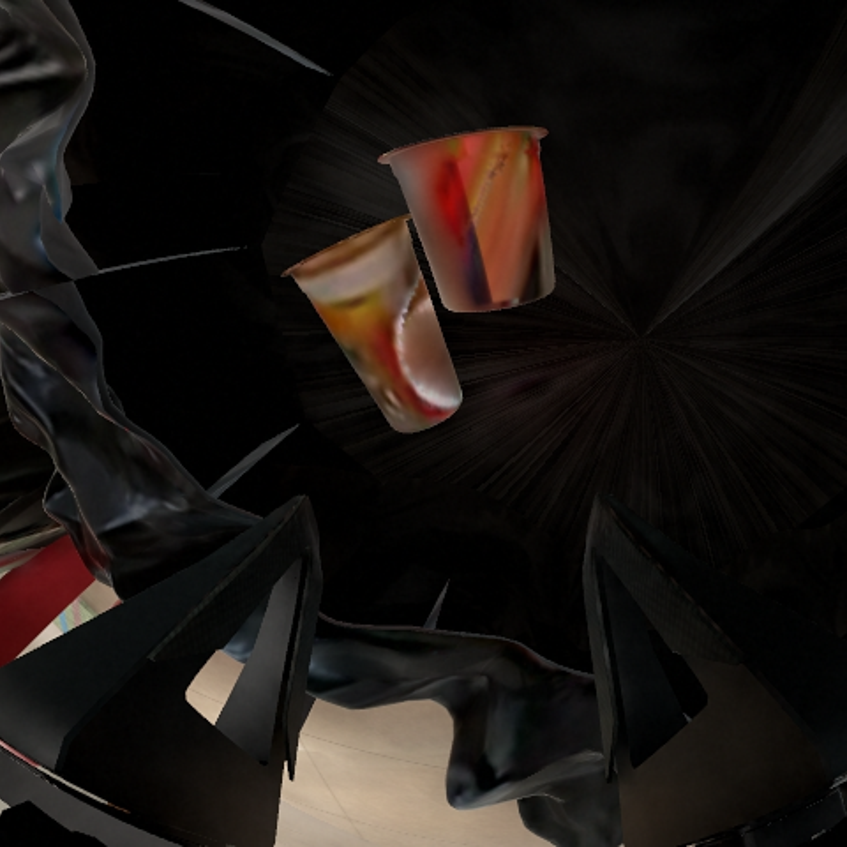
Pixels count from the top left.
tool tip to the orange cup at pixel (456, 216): 9 centimetres.
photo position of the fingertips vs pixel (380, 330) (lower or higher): Lower.
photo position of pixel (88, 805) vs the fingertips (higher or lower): Lower.
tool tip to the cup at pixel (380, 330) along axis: 8 centimetres.
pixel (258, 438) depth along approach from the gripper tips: 13 centimetres.
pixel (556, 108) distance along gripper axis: 13 centimetres.
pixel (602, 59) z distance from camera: 14 centimetres.
